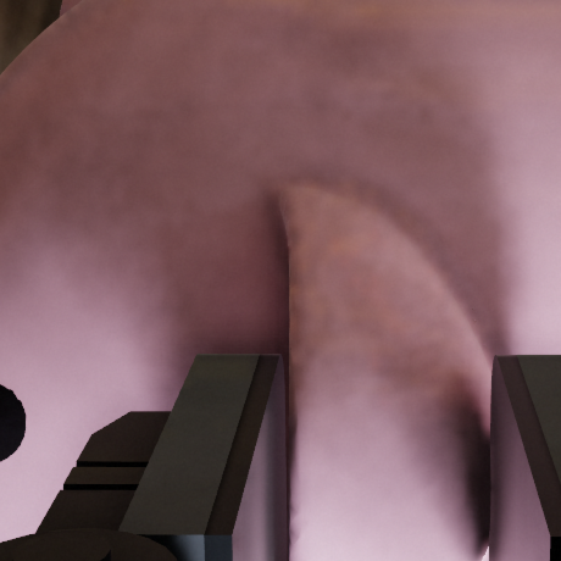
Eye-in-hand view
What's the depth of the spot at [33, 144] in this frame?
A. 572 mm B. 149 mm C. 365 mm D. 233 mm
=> B
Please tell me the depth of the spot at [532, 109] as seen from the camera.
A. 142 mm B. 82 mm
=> A
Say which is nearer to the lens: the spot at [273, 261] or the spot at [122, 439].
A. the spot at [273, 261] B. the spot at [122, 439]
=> B
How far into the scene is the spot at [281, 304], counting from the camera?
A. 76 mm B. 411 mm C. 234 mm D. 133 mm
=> D
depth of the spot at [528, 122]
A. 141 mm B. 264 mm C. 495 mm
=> A
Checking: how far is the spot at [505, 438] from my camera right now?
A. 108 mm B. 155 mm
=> A
